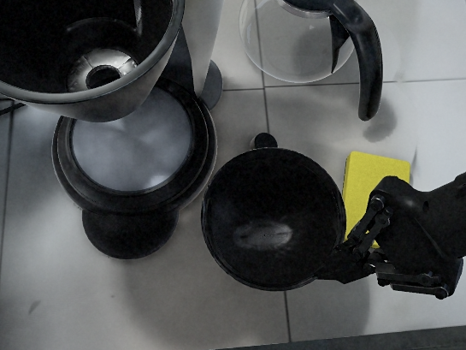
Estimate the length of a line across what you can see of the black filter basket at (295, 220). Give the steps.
True size ≈ 13.4 cm
Edge pixels: (230, 276), (313, 160)
Size in the image = √((313 − 230)² + (276 − 160)²) = 143 px
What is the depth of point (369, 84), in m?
0.53
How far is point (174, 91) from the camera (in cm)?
55.8
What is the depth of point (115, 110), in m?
0.33
